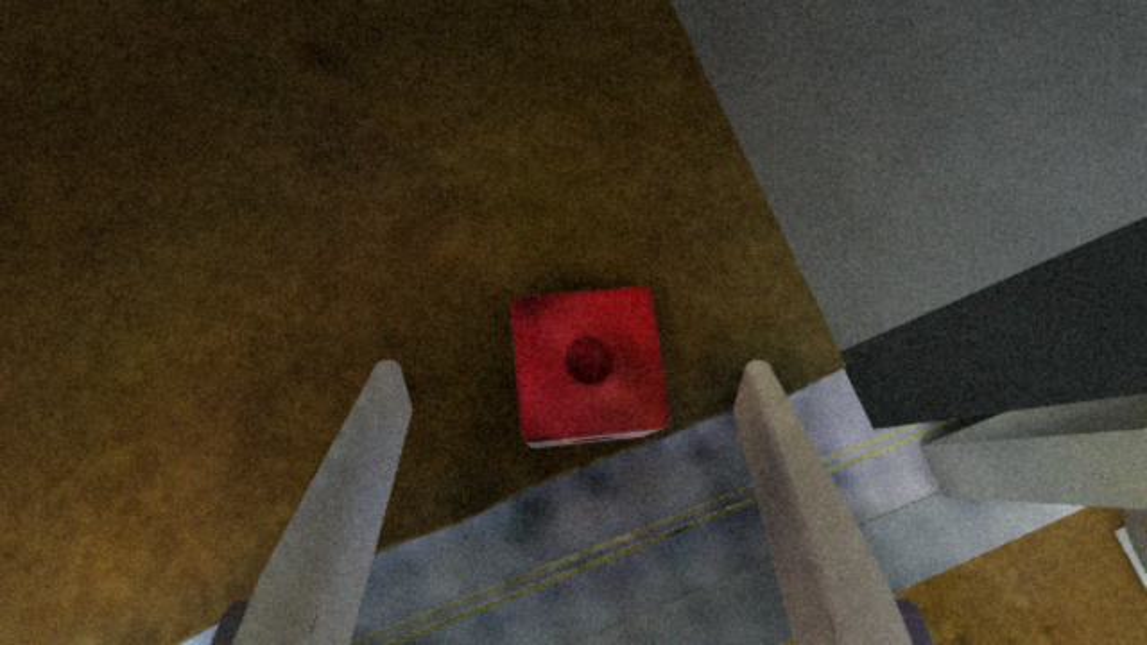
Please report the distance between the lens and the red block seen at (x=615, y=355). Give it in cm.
12.9

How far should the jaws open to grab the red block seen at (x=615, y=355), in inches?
1.3

